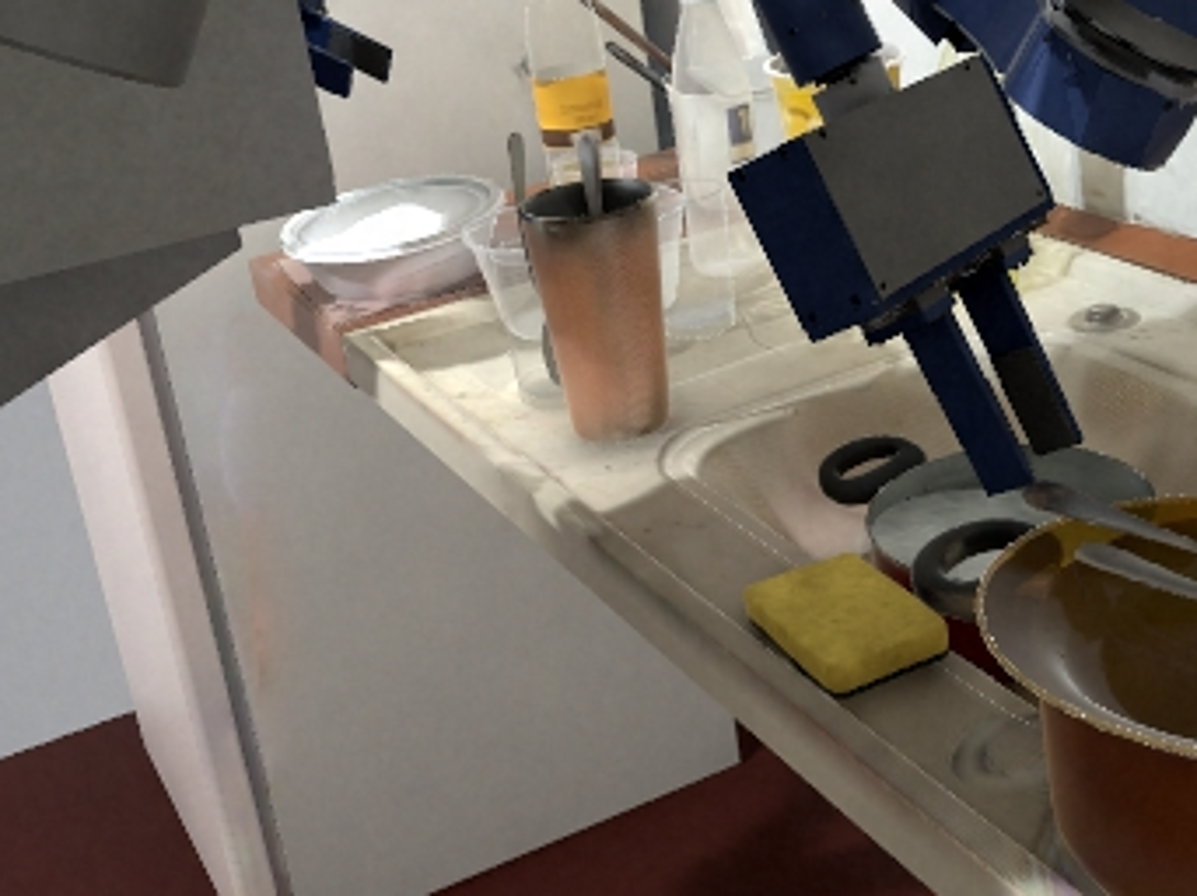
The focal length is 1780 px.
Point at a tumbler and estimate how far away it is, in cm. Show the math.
Location: (589, 285)
Endpoints: (542, 314), (664, 306)
Apparent span = sqrt((664 - 542)^2 + (314 - 306)^2) = 122 px
Physical span ≈ 8.2 cm
Distance from the camera = focal length * physical span / apparent span = 1780 * 8.2 / 122 = 119.6 cm
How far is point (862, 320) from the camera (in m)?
0.753
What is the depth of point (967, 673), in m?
0.903
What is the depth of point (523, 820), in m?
2.145
